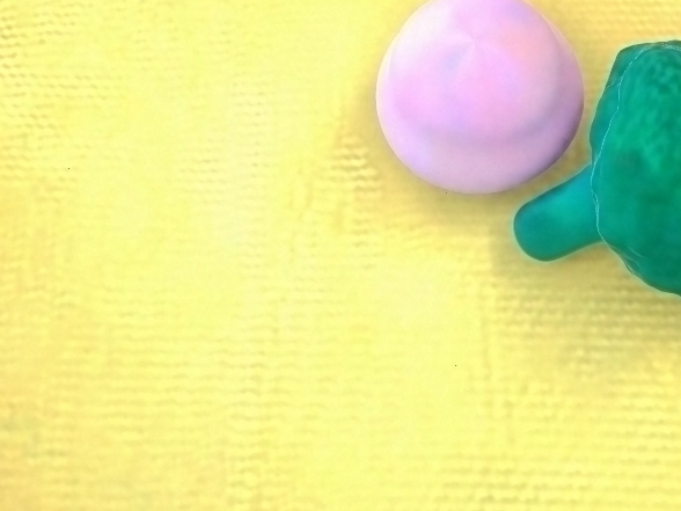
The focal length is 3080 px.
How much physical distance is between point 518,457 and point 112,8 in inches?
5.30

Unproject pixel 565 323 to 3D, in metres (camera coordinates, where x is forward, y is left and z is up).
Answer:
(0.640, -0.047, -0.014)

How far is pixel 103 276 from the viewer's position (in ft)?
2.13

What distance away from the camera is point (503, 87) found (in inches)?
24.43

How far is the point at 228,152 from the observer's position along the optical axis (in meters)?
0.66

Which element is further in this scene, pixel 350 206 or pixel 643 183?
pixel 350 206

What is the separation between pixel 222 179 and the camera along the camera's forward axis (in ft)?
2.15

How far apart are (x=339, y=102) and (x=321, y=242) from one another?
32mm

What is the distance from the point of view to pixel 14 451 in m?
0.64

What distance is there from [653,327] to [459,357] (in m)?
0.04

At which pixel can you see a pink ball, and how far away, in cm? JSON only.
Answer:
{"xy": [480, 129], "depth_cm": 62.3}

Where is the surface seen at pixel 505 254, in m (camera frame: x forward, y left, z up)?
(0.647, -0.035, 0.000)

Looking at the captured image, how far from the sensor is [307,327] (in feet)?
2.11

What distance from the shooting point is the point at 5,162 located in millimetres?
660

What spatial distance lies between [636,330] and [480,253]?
37 mm

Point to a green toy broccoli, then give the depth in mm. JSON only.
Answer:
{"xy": [668, 187], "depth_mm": 599}

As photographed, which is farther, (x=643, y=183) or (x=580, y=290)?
(x=580, y=290)

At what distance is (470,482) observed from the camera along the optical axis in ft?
2.06
